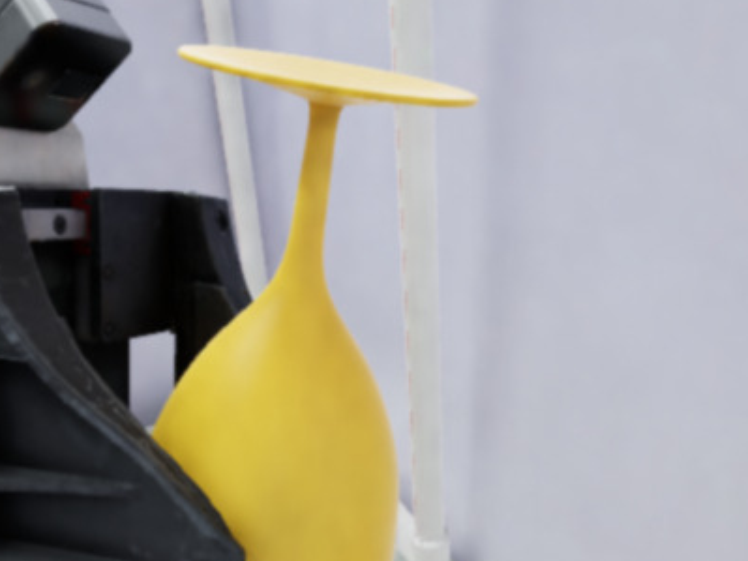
Question: distance from fingertips to the yellow wine glass at 300,520?
Answer: 4.1 inches.

Question: In gripper-forward terms, how far away is the spot at 735,106 from the tips?
Answer: 12.6 inches.

Question: Relative to my gripper, is the spot at 735,106 on the left or the right?
Answer: Right.

